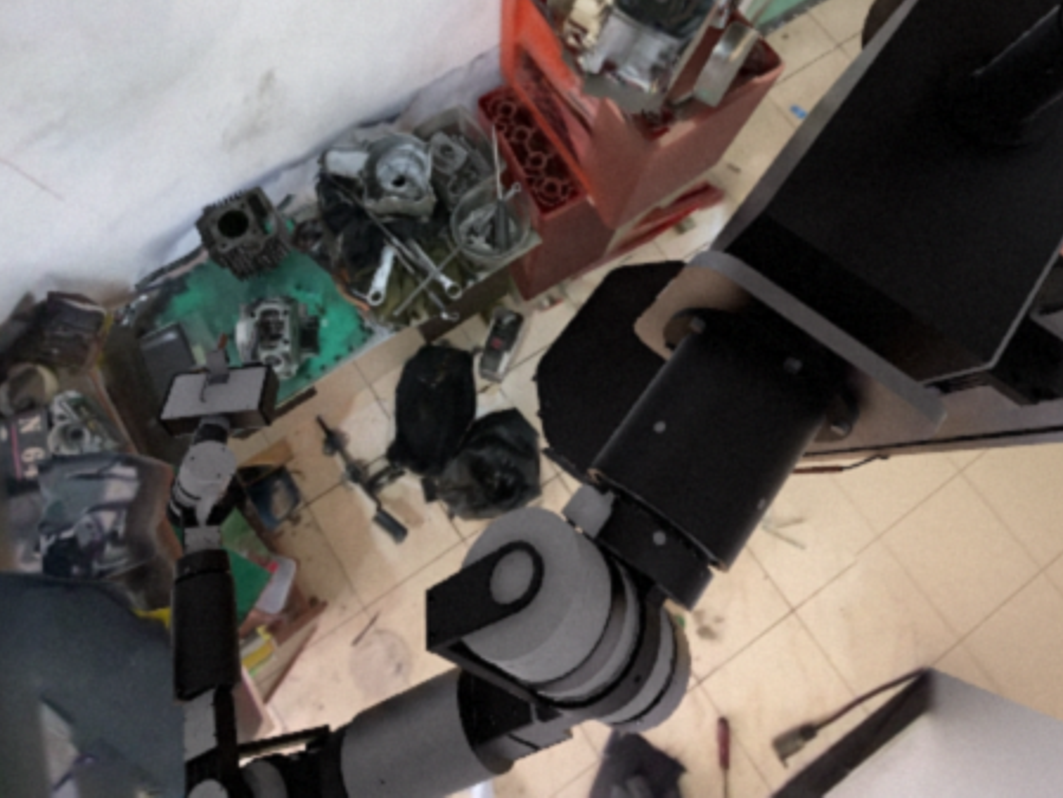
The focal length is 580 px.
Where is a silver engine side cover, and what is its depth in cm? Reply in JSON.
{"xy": [372, 171], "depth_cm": 101.0}
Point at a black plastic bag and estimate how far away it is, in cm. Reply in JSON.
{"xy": [481, 472], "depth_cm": 140.4}
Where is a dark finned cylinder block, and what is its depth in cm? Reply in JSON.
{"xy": [237, 252], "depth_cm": 99.4}
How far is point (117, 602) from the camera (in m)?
0.785
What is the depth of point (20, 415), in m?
0.911
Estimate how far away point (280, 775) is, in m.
0.552
